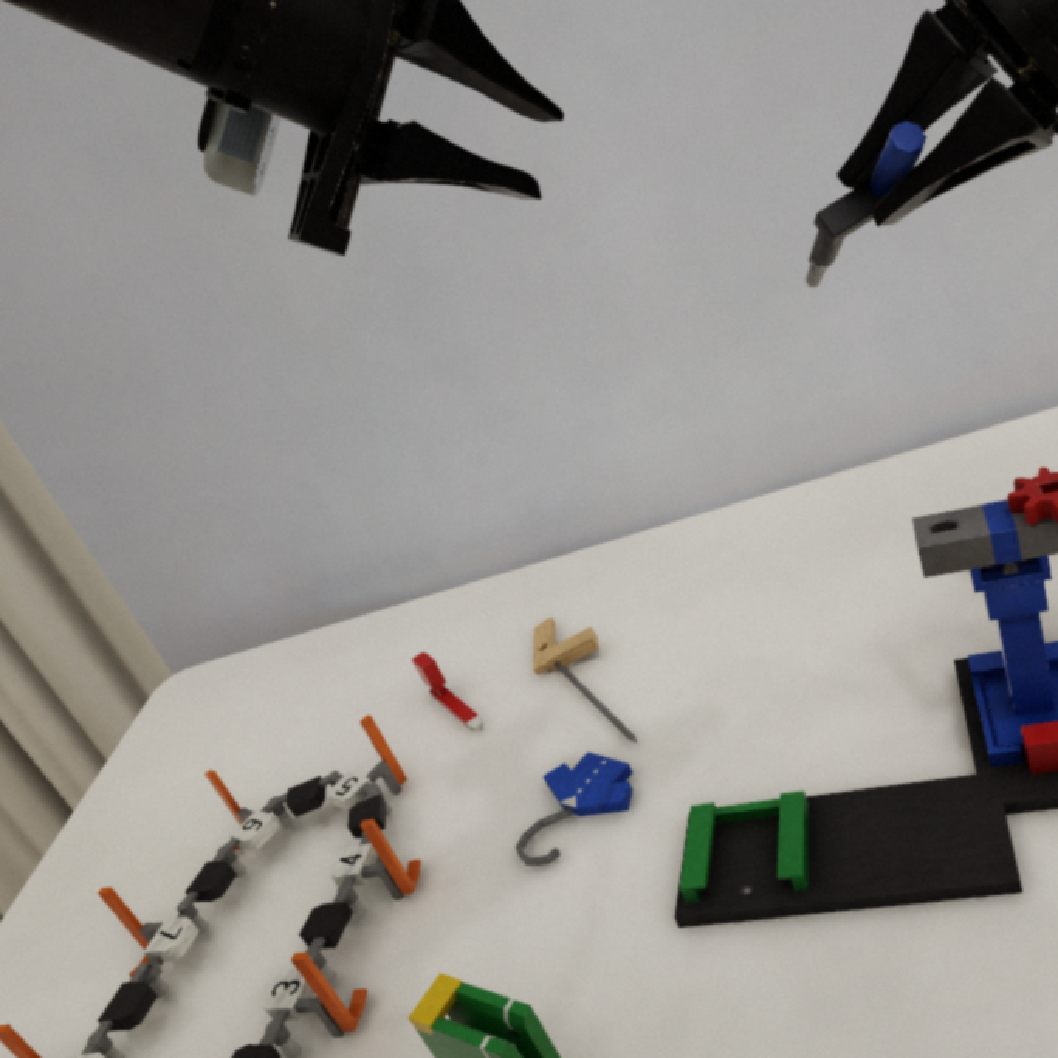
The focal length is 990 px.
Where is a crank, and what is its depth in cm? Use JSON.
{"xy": [889, 161], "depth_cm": 40.5}
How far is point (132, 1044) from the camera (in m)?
0.531
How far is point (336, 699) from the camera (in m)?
0.772
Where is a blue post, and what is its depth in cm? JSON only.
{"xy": [1024, 676], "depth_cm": 50.9}
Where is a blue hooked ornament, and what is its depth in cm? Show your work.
Pixel: (589, 796)
Edges: (520, 837), (627, 763)
Apparent span = sqrt((627 - 520)**2 + (837 - 763)**2) = 130 px
True span ~ 7.4 cm
Depth = focal length * true span / apparent span = 990 * 7.4 / 130 = 56.4 cm
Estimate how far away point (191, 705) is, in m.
0.834
